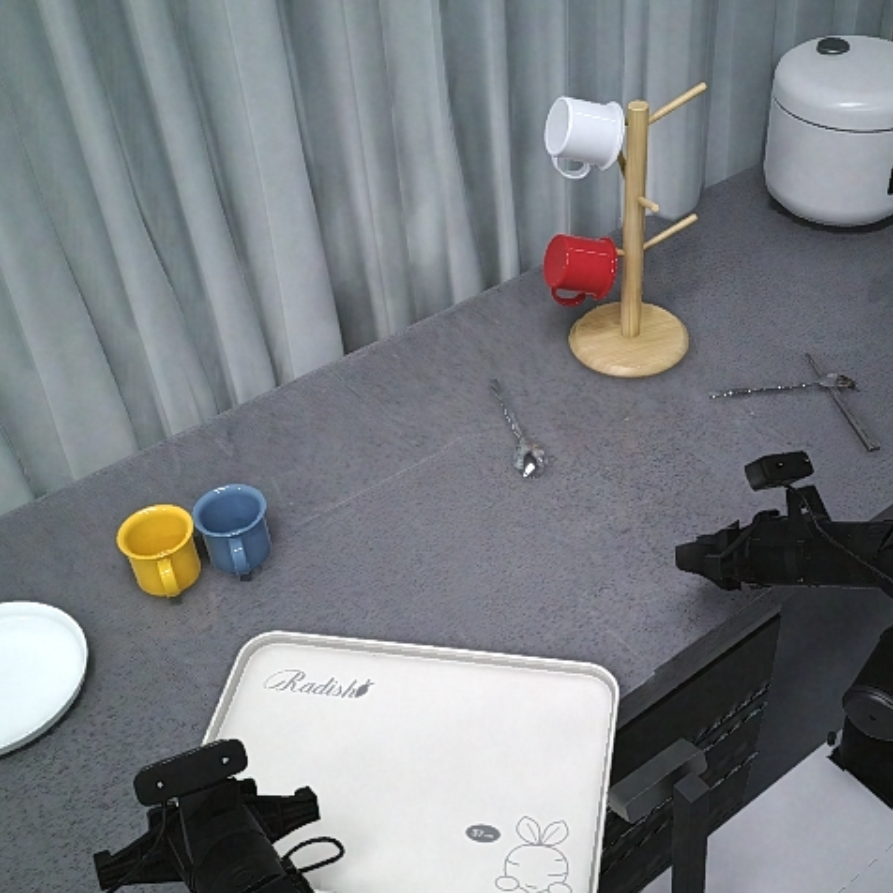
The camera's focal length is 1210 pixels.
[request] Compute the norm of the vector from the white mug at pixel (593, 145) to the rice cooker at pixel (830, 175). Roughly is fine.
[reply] 0.5 m
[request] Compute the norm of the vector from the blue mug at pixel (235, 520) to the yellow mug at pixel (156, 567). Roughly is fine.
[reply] 0.1 m
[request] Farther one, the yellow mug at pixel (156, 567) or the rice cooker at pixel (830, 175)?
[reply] the rice cooker
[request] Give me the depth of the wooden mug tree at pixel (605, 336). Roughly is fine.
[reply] 1.5 m
